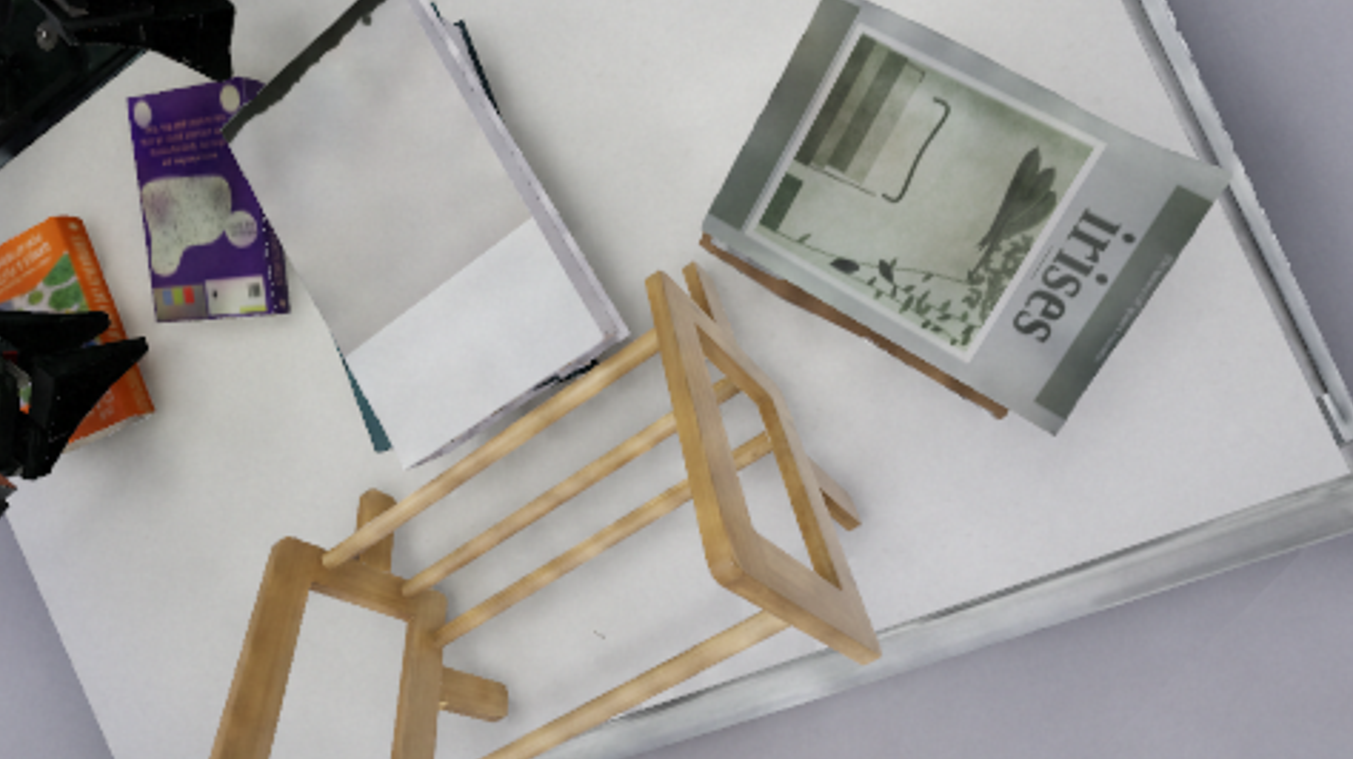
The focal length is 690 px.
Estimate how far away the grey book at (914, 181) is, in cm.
35.1
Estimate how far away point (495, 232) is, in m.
0.428
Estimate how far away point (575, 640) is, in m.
0.568
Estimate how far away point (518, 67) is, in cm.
53.3
